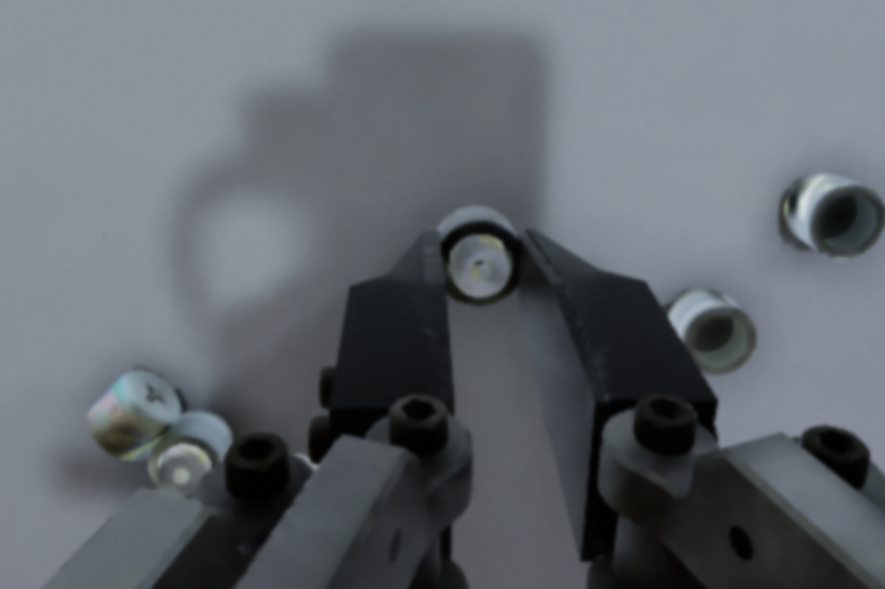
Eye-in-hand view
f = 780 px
What distance is the short hollow cylinder at column 850, row 224 from the camera at? Report lengths in inches. Answer: 6.0 in
Would the gripper have to move left or right to meet the short hollow cylinder at column 850, row 224? Answer: right
